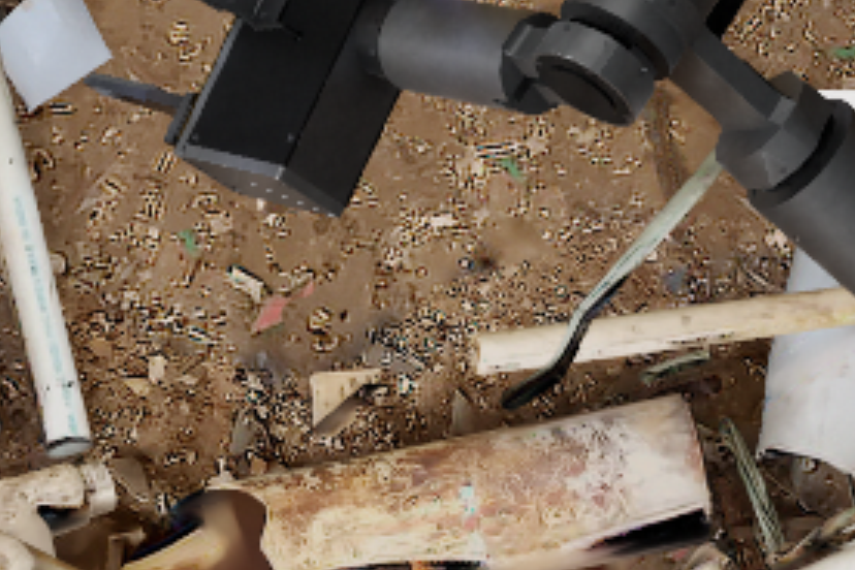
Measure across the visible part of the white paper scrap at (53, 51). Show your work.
Actual size ≈ 5.6 cm
Endpoints: (27, 0), (71, 86)
Size in pixels = √((71 − 27)² + (86 − 0)²) = 97 px
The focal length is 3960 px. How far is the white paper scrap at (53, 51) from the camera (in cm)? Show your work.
Depth = focal length × actual size / size in pixels = 3960 × 5.6 / 97 = 228.6 cm
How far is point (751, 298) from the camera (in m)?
2.170
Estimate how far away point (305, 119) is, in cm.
173.1
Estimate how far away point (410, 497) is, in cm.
210.5
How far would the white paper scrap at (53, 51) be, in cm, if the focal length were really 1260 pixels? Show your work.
Depth = focal length × actual size / size in pixels = 1260 × 5.6 / 97 = 72.7 cm
